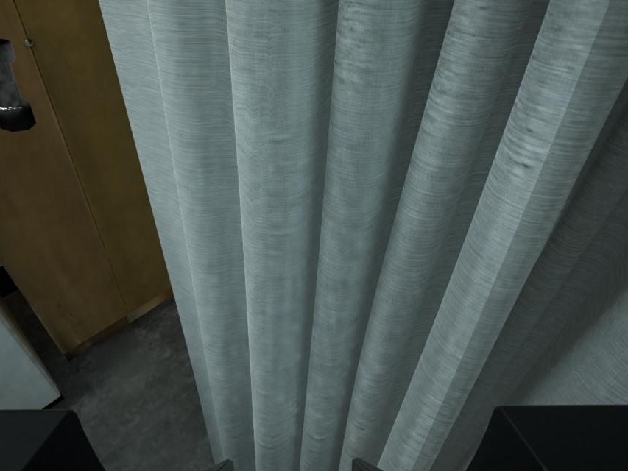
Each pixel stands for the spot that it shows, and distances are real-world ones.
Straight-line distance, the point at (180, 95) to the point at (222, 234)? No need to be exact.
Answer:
19 cm.
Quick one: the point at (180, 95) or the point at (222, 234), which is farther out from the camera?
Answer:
The point at (222, 234).
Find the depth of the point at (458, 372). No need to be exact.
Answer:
31 cm.
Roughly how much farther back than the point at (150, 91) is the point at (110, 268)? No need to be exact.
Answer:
92 cm.
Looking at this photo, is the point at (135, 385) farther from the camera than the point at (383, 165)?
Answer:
Yep.
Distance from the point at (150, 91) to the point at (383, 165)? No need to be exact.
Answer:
37 cm.
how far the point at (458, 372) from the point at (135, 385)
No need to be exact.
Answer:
151 cm.
